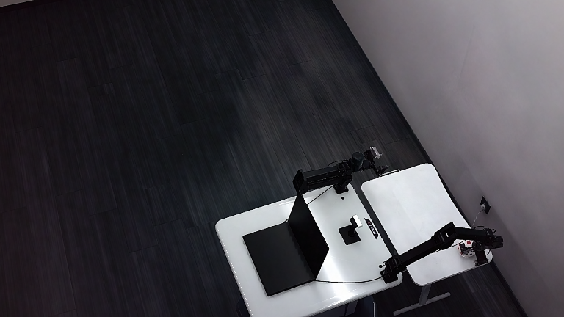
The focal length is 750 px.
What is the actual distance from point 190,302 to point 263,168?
3.720 ft

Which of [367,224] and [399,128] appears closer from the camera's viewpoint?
[367,224]

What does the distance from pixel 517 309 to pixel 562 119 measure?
4.702ft

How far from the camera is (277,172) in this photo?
518.8 cm

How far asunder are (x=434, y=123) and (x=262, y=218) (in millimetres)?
1575

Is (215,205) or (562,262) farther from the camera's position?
(215,205)

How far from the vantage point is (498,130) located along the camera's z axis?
418.5cm

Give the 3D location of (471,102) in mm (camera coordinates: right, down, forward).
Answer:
(1114, -331, 4406)

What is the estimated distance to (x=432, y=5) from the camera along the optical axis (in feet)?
14.989

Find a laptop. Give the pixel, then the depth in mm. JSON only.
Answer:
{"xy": [302, 249], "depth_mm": 3845}

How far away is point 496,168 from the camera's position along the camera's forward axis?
169.76 inches

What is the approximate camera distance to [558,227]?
3.844 meters

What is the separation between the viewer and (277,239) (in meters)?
3.906

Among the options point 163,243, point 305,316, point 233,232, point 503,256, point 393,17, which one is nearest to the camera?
point 305,316

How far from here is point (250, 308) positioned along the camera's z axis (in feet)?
12.066

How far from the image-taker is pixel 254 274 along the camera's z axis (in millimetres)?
3797

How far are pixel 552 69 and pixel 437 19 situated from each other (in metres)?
1.145

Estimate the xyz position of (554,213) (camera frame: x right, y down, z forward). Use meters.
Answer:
(1.403, 0.285, 3.845)
